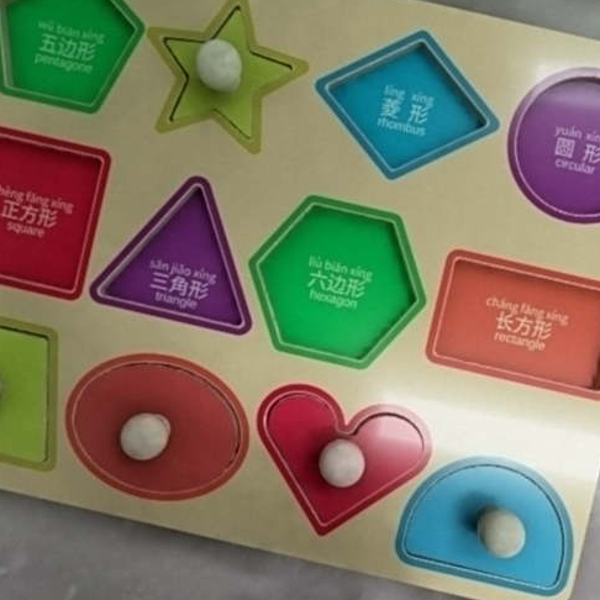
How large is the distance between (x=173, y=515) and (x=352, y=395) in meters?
0.068

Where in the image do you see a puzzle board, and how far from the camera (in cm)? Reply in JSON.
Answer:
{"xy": [90, 225], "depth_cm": 13.5}

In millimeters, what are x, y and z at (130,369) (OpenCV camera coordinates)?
(-53, 22, 132)

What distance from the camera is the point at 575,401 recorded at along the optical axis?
12.0 cm

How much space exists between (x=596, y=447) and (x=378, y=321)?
0.079 m

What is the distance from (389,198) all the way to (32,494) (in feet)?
0.482

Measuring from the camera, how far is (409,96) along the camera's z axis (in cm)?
13.0

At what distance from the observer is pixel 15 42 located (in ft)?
0.464

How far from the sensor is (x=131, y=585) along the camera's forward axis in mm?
137

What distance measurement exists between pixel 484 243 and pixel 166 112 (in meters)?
0.108

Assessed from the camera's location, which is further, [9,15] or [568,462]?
[9,15]

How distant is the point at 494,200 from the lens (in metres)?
0.124

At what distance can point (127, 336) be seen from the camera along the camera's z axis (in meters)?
0.133

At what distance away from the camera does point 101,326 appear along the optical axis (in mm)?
133

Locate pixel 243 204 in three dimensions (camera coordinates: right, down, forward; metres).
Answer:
(-0.017, -0.030, 0.131)

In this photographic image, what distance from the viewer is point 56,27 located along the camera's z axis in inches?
5.53
